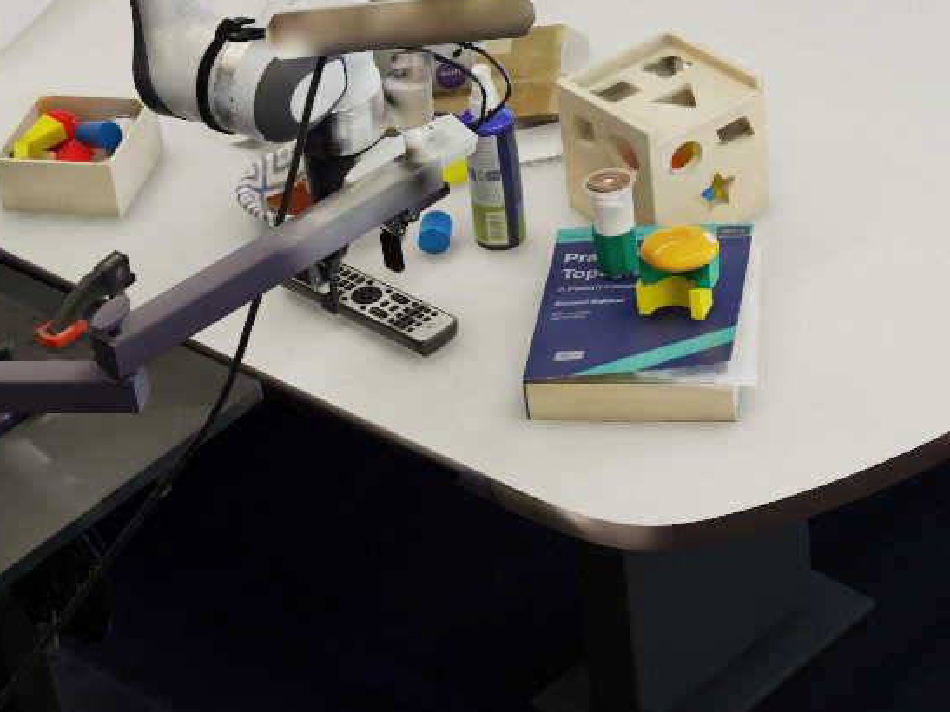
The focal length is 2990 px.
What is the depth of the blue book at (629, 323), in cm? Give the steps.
Real span ≈ 19.7 cm
Edge pixels: (535, 323), (758, 323)
Apparent span = 758 - 535 = 223 px
Distance = focal length · real span / apparent span = 2990 · 19.7 / 223 = 264.1 cm
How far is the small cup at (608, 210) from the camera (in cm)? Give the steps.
Real span ≈ 6.1 cm
Edge pixels: (608, 168), (608, 235)
Apparent span = 235 - 168 = 67 px
Distance = focal length · real span / apparent span = 2990 · 6.1 / 67 = 272.2 cm
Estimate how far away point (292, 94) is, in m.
2.531
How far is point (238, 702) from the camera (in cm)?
351.3
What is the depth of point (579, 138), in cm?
284.0
